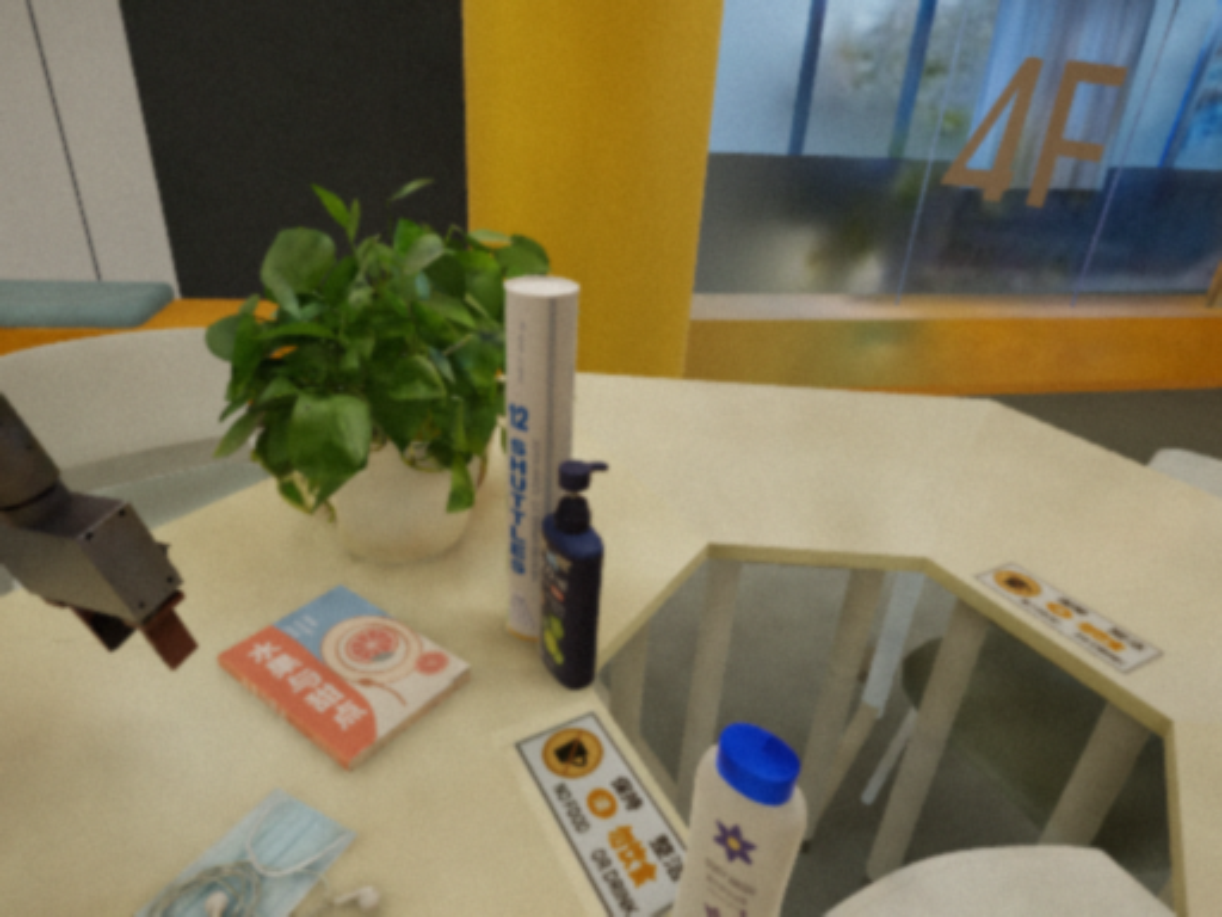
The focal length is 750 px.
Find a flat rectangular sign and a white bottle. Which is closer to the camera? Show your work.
Flat rectangular sign: pixel (562, 760), depth ≈ 68.6 cm
White bottle: pixel (726, 853), depth ≈ 47.1 cm
Compare the depths: 47.1 < 68.6
Closer: white bottle
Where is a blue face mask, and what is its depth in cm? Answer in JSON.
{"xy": [287, 832], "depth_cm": 60.5}
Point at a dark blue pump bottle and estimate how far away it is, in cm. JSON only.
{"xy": [569, 574], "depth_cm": 69.9}
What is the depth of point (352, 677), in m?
0.742
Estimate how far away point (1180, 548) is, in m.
1.082
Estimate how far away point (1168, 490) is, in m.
1.243
